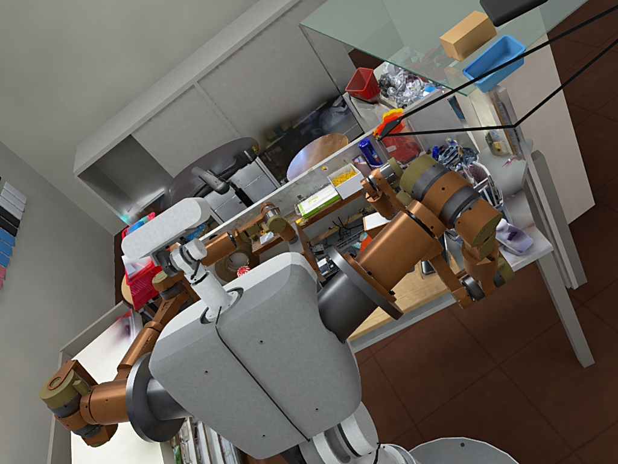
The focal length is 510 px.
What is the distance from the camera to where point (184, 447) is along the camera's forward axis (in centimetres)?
213.0

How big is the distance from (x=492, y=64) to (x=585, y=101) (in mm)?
1446

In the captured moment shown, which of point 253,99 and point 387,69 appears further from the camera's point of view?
point 253,99

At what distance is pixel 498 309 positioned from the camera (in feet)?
7.025

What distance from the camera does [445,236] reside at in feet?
4.804

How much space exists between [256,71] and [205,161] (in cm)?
62.7

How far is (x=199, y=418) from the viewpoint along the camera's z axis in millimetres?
878

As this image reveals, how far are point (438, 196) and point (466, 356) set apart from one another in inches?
56.83

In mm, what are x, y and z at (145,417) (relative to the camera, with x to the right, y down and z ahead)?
(-293, 332, 910)

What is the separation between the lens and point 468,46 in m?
1.614

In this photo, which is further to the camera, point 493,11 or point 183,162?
point 183,162

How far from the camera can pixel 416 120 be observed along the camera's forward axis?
1607 mm

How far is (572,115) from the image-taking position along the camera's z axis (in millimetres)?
2631

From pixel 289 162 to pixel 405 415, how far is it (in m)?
1.930

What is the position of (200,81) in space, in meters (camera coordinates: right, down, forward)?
(-0.641, -0.888, 3.010)

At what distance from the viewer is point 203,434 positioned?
229.5cm

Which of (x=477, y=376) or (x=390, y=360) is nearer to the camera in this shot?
(x=477, y=376)

